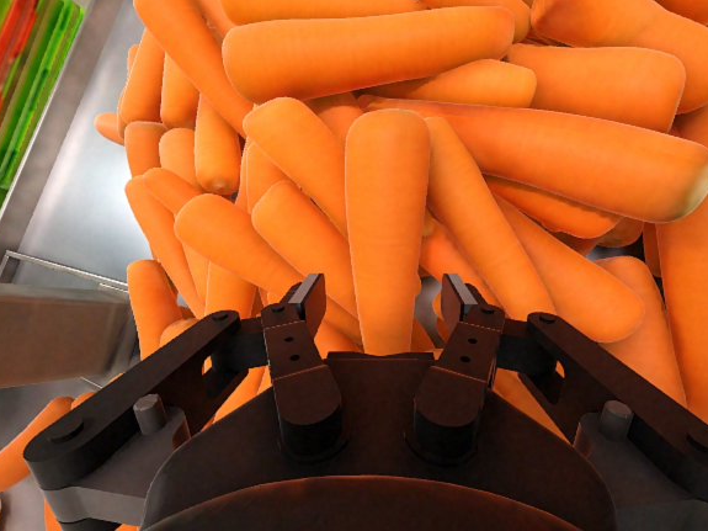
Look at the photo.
- the carrot at x=436, y=48 measured length (cm): 17.5
- depth to the carrot at x=436, y=48 (cm): 17.4
- measured distance the orange carrot at x=664, y=182 to the carrot at x=436, y=48 (cm): 13.7
